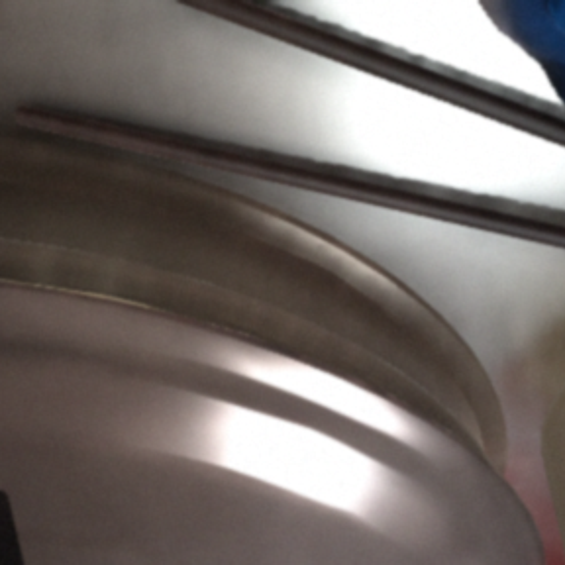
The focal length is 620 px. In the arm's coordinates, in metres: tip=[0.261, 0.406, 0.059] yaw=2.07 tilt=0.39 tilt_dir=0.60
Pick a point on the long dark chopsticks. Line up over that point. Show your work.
Long dark chopsticks: pixel (212, 154)
Going straight down, the gripper lands at: (341, 87)
Offset right in the picture: about -0.038 m
Offset up in the picture: about -0.017 m
Picture right, in the arm's axes = (cos(yaw), sin(yaw)) = (cos(2.07), sin(2.07)) = (-0.479, 0.878)
Picture up, in the arm's axes = (-sin(yaw), cos(yaw)) = (-0.878, -0.479)
Move = offset right * picture right + offset up * picture up = -0.038 * (-0.479, 0.878) + (-0.017) * (-0.878, -0.479) = (0.033, -0.025) m
Target = tip + move = (0.261, 0.406) + (0.033, -0.025) = (0.294, 0.381) m
Length of the move = sqrt(0.033^2 + (-0.025)^2) = 0.041 m
Lined up already (within 0.02 m)? 0.041 >= 0.02, so no
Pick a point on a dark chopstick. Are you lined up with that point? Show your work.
Dark chopstick: pixel (310, 34)
Going straight down, the gripper lands at: (341, 87)
Offset right in the picture: about -0.008 m
Offset up in the picture: about 0.018 m
Picture right, in the arm's axes = (cos(yaw), sin(yaw)) = (cos(2.07), sin(2.07)) = (-0.479, 0.878)
Picture up, in the arm's axes = (-sin(yaw), cos(yaw)) = (-0.878, -0.479)
Move = offset right * picture right + offset up * picture up = -0.008 * (-0.479, 0.878) + 0.018 * (-0.878, -0.479) = (-0.012, -0.016) m
Target = tip + move = (0.261, 0.406) + (-0.012, -0.016) = (0.249, 0.390) m
Length of the move = sqrt((-0.012)^2 + (-0.016)^2) = 0.02000 m
Lined up (within 0.02 m)? 0.02000 >= 0.02, so no
